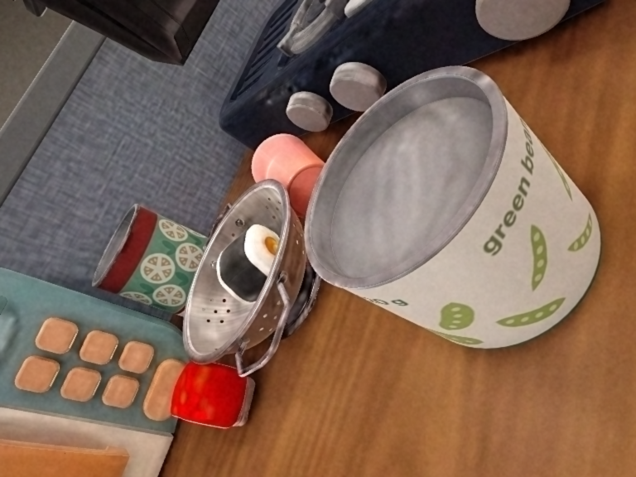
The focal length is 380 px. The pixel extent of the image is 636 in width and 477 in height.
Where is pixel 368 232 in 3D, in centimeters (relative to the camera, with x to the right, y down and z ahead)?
(1.4, -0.2, 11.0)

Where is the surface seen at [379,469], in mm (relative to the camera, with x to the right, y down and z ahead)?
(20, 77, 127)

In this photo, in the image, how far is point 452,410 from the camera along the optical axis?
0.383ft

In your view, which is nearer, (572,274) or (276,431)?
(572,274)

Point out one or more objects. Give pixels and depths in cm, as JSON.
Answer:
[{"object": "red toy", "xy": [209, 395], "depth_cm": 18.5}, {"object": "silver strainer", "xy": [292, 300], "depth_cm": 17.7}]

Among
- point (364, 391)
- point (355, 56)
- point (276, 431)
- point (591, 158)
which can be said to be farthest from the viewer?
point (355, 56)

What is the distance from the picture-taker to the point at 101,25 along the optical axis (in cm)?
8.2

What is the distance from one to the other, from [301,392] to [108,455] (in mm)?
125

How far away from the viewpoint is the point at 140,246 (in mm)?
239

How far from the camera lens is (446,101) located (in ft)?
0.357

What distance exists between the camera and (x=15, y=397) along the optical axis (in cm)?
20.0

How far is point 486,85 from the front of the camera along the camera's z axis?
0.282 feet

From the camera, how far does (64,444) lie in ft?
0.703

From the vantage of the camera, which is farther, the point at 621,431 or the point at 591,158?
the point at 591,158

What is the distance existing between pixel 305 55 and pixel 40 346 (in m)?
0.221

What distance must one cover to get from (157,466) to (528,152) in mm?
264

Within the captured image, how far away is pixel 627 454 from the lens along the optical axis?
83 mm

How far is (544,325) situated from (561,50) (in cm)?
10.8
